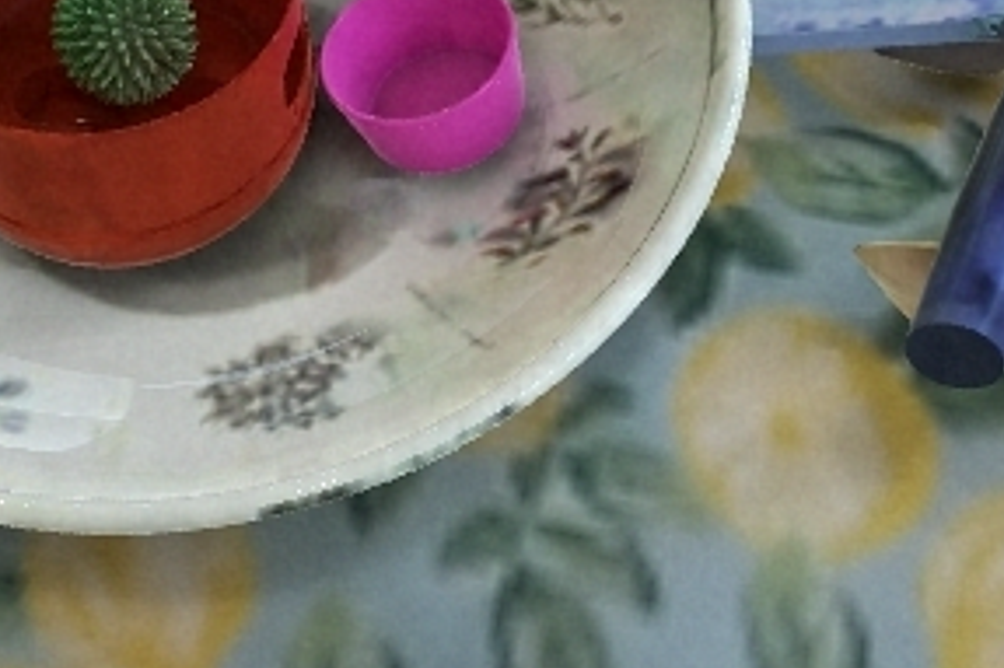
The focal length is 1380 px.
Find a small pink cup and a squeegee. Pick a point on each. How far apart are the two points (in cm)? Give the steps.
Small pink cup: pixel (400, 82), depth ≈ 44.6 cm
Squeegee: pixel (988, 208), depth ≈ 32.1 cm
Difference across the image ≈ 14.5 cm
Depth difference = 44.6 - 32.1 = 12.5 cm
Total distance = √(difference across the image² + depth difference²) = √(14.5² + 12.5²) = 19.1 cm
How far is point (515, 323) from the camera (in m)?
0.371
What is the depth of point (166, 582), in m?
0.388
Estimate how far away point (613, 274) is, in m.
0.353
